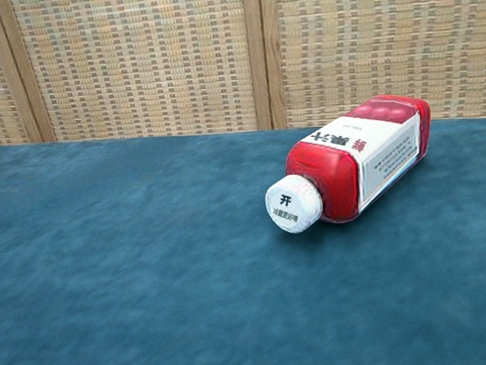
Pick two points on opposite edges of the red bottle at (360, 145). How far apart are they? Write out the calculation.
Actual size ≈ 7.3 cm
Edge pixels: (339, 117), (391, 185)
Size in pixels = √((391 − 339)² + (185 − 117)²) = 86 px
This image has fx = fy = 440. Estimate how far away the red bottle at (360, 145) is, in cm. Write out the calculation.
Distance = focal length × actual size ÷ size in pixels = 440 × 7.3 ÷ 86 = 37.3 cm
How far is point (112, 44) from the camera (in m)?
0.882
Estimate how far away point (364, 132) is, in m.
0.349
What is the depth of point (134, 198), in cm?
42.8
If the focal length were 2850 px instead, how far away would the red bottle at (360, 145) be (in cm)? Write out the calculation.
Distance = focal length × actual size ÷ size in pixels = 2850 × 7.3 ÷ 86 = 241.9 cm
